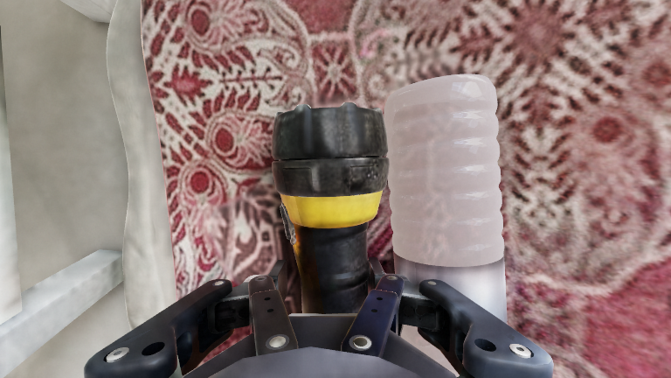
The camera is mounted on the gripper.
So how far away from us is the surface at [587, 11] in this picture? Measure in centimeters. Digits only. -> 13.7
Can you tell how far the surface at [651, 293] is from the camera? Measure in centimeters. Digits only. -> 11.8
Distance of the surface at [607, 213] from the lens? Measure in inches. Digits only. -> 5.0
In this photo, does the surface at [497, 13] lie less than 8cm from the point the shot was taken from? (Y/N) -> N
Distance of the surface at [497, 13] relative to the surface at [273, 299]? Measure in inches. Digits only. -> 8.0
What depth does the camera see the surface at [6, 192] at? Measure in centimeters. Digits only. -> 15.7
